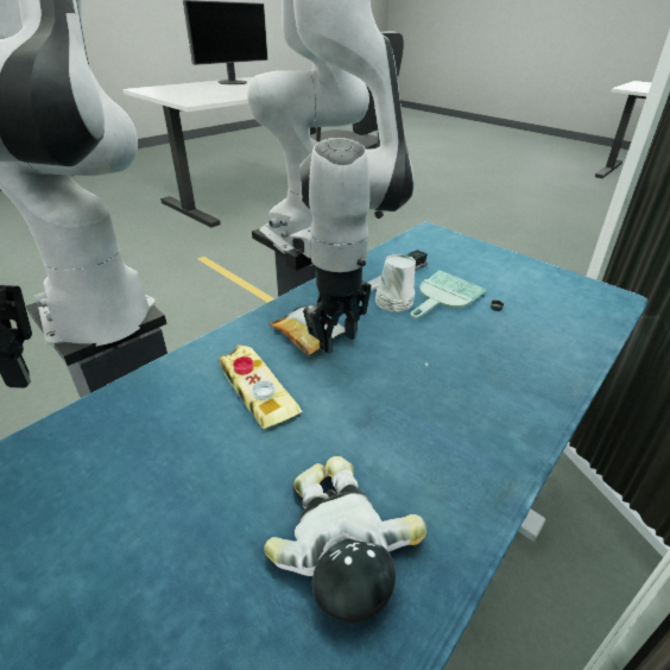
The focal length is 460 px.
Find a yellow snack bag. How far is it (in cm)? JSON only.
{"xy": [272, 416], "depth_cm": 65.8}
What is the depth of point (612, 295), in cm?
101.3
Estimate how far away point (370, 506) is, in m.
0.523
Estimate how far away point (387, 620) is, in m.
0.460
